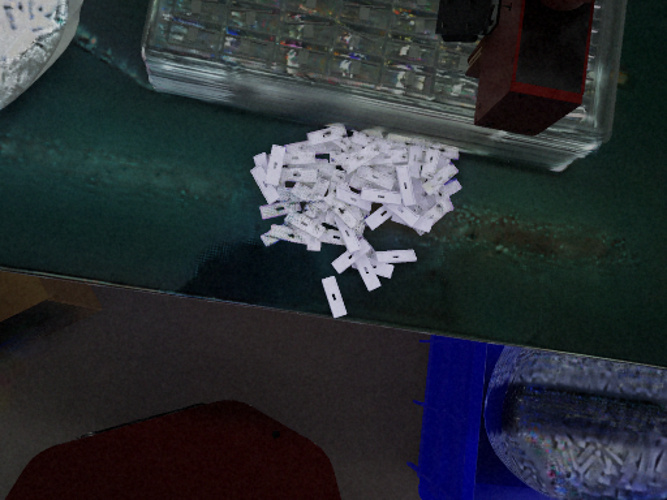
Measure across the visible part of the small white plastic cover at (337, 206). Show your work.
Actual size ≈ 3.6 cm
Opposite edges: (327, 195), (354, 225)
Size in pixels = √((354 - 327)² + (225 - 195)²) = 40 px
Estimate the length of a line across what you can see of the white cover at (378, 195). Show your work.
Actual size ≈ 3.6 cm
Opposite edges: (360, 193), (400, 199)
Size in pixels = √((400 - 360)² + (199 - 193)²) = 40 px
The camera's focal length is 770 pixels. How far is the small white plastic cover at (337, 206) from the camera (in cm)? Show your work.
Distance from the camera = focal length · actual size / size in pixels = 770 · 3.6 / 40 = 69.3 cm
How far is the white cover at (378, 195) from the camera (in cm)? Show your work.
Distance from the camera = focal length · actual size / size in pixels = 770 · 3.6 / 40 = 69.3 cm
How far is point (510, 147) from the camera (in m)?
0.68
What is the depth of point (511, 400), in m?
1.27
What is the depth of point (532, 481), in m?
1.26
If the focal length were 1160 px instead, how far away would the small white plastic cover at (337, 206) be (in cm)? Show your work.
Distance from the camera = focal length · actual size / size in pixels = 1160 · 3.6 / 40 = 104.4 cm
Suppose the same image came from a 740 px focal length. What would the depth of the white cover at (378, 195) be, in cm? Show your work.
Distance from the camera = focal length · actual size / size in pixels = 740 · 3.6 / 40 = 66.6 cm
